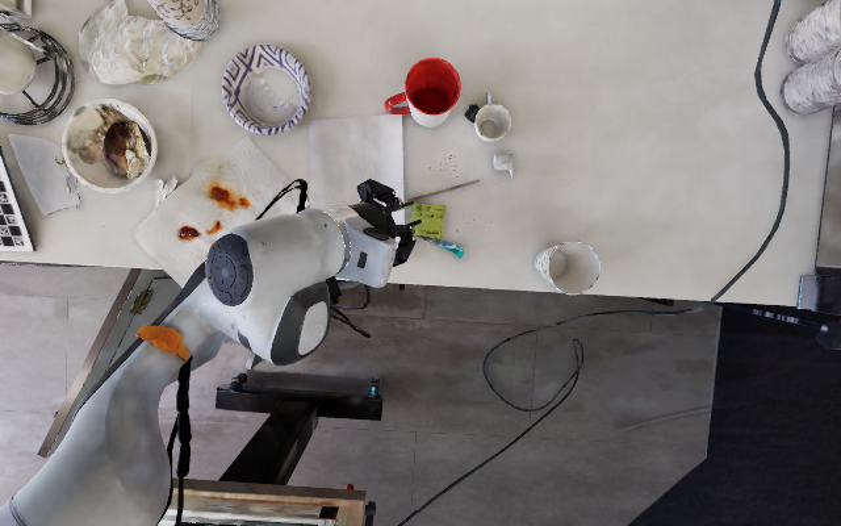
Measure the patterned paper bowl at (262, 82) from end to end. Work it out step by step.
Physical size ~ 15.3 cm
Edge pixels: (266, 44), (266, 135)
Size in the image = 135 - 44 = 91 px
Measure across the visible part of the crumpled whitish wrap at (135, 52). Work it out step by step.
Physical size ~ 18.0 cm
Edge pixels: (83, 26), (177, 74)
Size in the image = sqrt((177 - 83)**2 + (74 - 26)**2) = 106 px
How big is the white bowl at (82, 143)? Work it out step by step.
Physical size ~ 15.7 cm
Edge pixels: (74, 111), (143, 180)
Size in the image = sqrt((143 - 74)**2 + (180 - 111)**2) = 98 px
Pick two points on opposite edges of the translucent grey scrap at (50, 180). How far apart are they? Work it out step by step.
Physical size ~ 13.8 cm
Edge pixels: (31, 136), (63, 208)
Size in the image = sqrt((63 - 31)**2 + (208 - 136)**2) = 79 px
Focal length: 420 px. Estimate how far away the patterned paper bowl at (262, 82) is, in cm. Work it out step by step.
Distance = focal length * physical size / size in the image = 420 * 15.3 / 91 = 70.6 cm
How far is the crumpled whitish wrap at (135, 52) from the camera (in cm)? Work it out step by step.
Distance = focal length * physical size / size in the image = 420 * 18.0 / 106 = 71.3 cm
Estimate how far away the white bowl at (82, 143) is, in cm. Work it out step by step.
Distance = focal length * physical size / size in the image = 420 * 15.7 / 98 = 67.3 cm
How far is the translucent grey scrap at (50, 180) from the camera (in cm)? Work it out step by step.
Distance = focal length * physical size / size in the image = 420 * 13.8 / 79 = 73.4 cm
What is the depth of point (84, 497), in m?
0.342
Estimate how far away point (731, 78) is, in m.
0.783
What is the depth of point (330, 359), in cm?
166.8
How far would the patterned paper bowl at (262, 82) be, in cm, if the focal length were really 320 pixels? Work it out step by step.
Distance = focal length * physical size / size in the image = 320 * 15.3 / 91 = 53.8 cm
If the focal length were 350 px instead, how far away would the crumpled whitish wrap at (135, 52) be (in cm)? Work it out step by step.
Distance = focal length * physical size / size in the image = 350 * 18.0 / 106 = 59.4 cm
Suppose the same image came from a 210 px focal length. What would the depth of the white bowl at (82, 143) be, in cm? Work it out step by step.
Distance = focal length * physical size / size in the image = 210 * 15.7 / 98 = 33.6 cm
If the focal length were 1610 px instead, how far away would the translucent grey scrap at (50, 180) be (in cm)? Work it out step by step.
Distance = focal length * physical size / size in the image = 1610 * 13.8 / 79 = 281.2 cm
